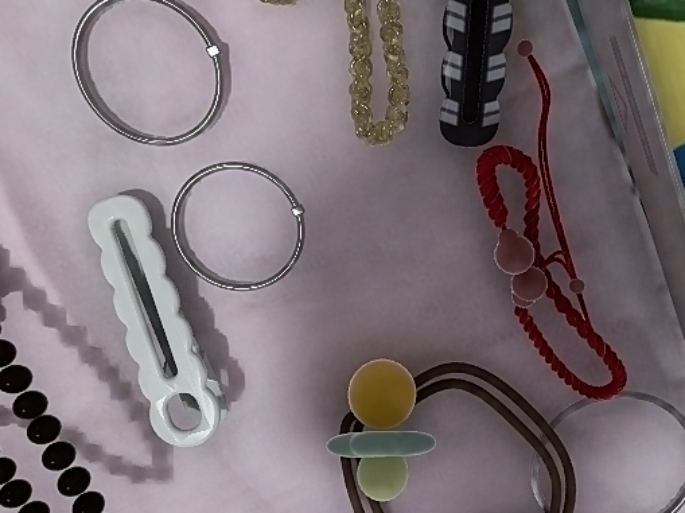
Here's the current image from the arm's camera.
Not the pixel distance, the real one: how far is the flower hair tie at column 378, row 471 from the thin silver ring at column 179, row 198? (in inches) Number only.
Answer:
3.0
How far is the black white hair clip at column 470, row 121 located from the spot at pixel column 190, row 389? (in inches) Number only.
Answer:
3.5
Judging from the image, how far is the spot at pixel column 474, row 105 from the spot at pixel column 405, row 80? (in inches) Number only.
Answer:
0.6
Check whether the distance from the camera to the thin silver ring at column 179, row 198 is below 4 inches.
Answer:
Nope
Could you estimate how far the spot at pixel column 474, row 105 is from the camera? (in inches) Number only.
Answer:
4.2
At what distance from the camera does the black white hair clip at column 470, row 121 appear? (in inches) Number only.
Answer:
4.3
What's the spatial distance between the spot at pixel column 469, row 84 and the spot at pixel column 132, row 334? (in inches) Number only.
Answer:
3.7
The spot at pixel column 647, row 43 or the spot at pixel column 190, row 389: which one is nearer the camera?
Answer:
spot at pixel column 647, row 43
